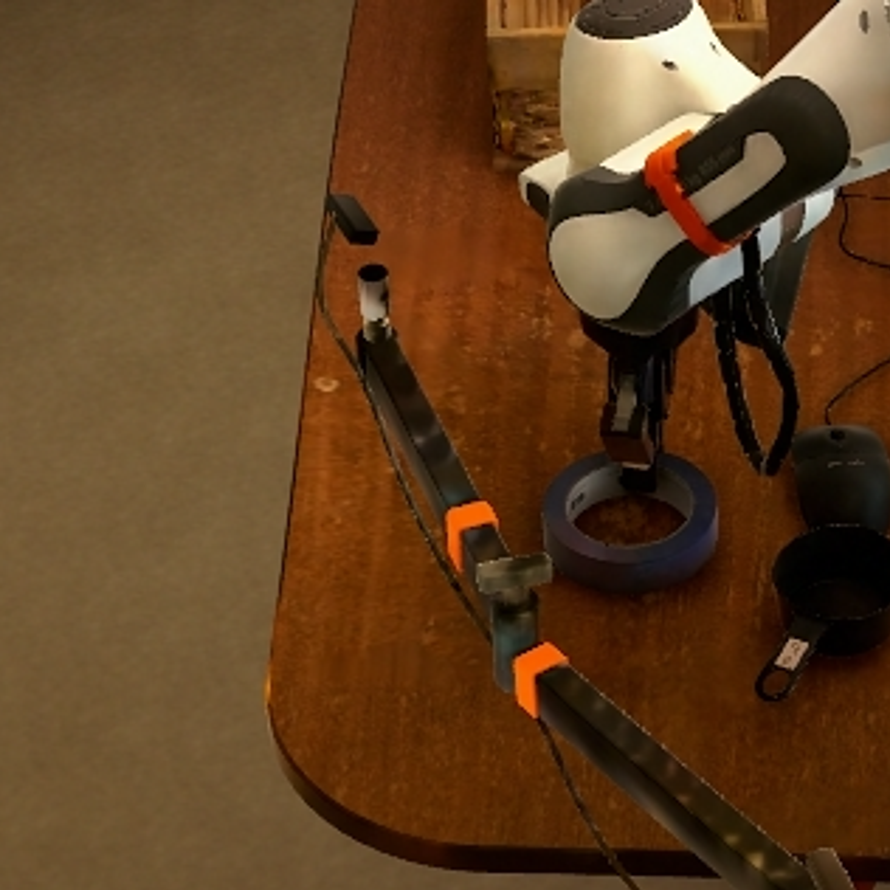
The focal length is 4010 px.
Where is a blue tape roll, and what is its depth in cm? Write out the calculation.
Position in the image: (694, 542)
Opposite edges: (544, 522), (718, 522)
Apparent span = 718 - 544 = 174 px
Real span ≈ 10.8 cm
Distance = focal length · real span / apparent span = 4010 · 10.8 / 174 = 248.9 cm
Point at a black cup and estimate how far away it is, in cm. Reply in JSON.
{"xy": [857, 590], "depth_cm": 247.6}
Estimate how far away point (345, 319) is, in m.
2.687
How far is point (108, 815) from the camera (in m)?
3.413
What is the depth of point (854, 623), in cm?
240.6
